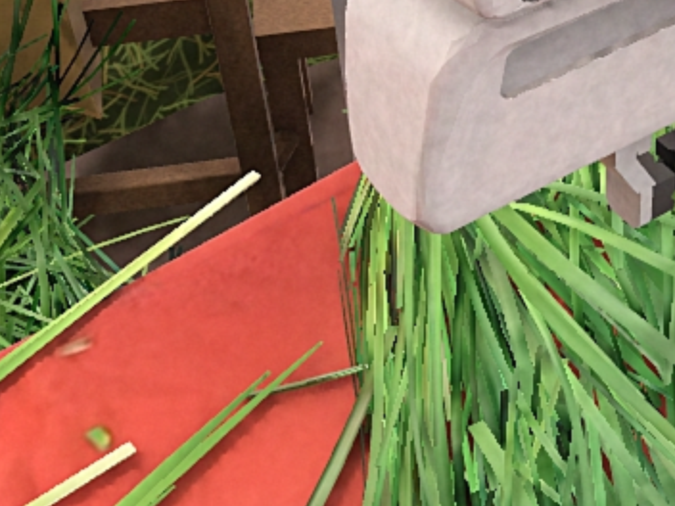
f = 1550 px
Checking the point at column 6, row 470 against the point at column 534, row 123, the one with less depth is the point at column 534, row 123.
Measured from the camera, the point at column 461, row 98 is 38.6 cm away.
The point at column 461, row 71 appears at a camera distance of 38.0 cm.
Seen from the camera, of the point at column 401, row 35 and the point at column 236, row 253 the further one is the point at column 236, row 253.
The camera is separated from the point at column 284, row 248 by 67.5 cm.
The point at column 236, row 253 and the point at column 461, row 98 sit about 30.2 cm from each other.
